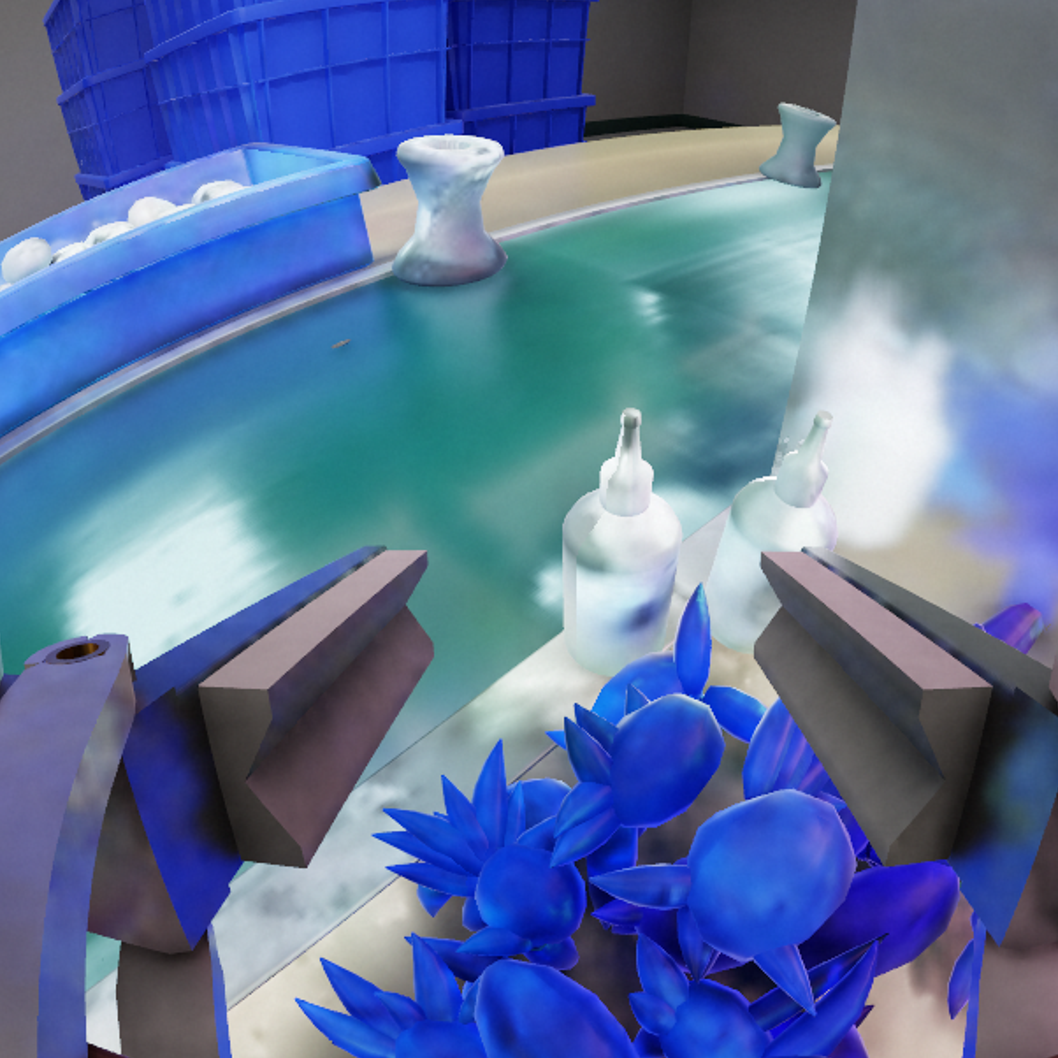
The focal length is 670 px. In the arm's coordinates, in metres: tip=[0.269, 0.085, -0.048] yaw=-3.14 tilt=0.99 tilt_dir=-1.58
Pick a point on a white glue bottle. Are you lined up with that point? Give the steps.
White glue bottle: pixel (601, 565)
Where the gripper would land if lowered vertically: (588, 734)
Error right in the picture ≈ 0.003 m
Error up in the picture ≈ 0.057 m
Picture right, in the arm's axes = (cos(yaw), sin(yaw)) = (cos(-3.14), sin(-3.14)) = (-1.000, -0.002)
Picture up, in the arm's axes = (-sin(yaw), cos(yaw)) = (0.002, -1.000)
Move = error right · picture right + error up · picture up = 0.003 · (-1.000, -0.002) + 0.057 · (0.002, -1.000) = (-0.003, -0.057) m
New position = tip + move = (0.269, 0.085) + (-0.003, -0.057) = (0.266, 0.028) m
Distance to move = √((-0.003)² + (-0.057)²) = 0.057 m
Lined up (within 0.02 m)? 0.057 ≥ 0.02, so no
